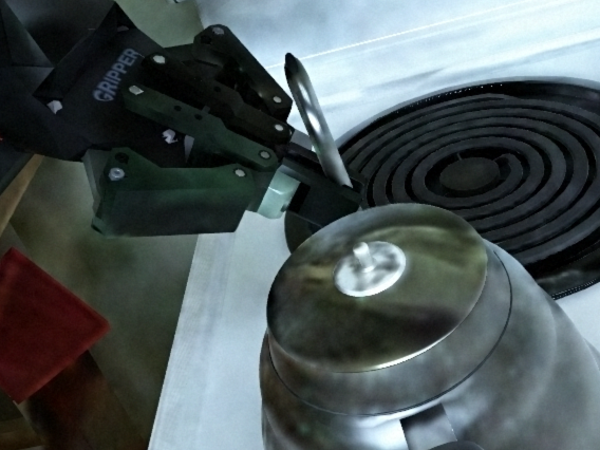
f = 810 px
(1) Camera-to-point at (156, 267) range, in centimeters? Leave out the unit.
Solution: 95.2
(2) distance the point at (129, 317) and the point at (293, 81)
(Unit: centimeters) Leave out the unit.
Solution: 72.4
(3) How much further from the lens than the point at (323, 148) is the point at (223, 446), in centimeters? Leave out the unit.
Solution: 5.3
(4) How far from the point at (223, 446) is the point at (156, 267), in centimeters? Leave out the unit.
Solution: 58.8
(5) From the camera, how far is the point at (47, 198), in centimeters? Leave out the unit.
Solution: 90.0
